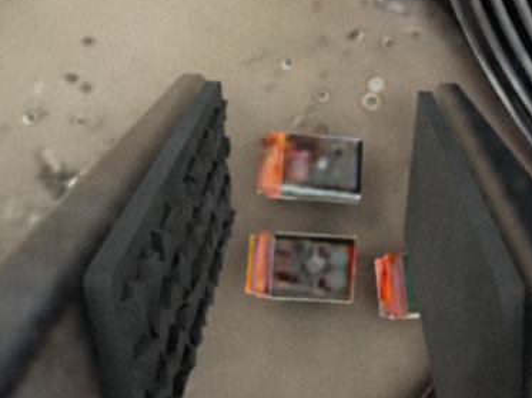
The lateral move that lines the hand up with pixel (x=64, y=66) is 5.0 centimetres left.
The straight-line distance between the gripper tips and pixel (x=213, y=47) is 4.5 centimetres.
From the hand camera's perspective, pixel (x=355, y=287) is offset from the gripper centerline by 2.9 centimetres down.
The axial distance from the jaws to pixel (x=64, y=66) is 3.3 centimetres.
